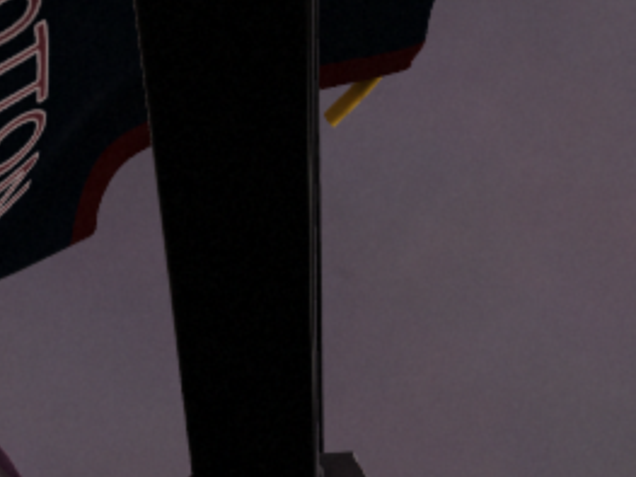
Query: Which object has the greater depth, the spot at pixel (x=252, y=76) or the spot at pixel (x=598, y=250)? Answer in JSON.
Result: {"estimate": "spot at pixel (x=598, y=250)"}
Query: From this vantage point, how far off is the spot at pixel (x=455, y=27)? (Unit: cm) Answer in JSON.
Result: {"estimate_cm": 105.5}
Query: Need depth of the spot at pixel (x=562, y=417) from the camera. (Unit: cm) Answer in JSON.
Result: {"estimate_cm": 98.1}
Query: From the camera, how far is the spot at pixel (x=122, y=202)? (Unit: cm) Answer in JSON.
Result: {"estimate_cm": 104.0}
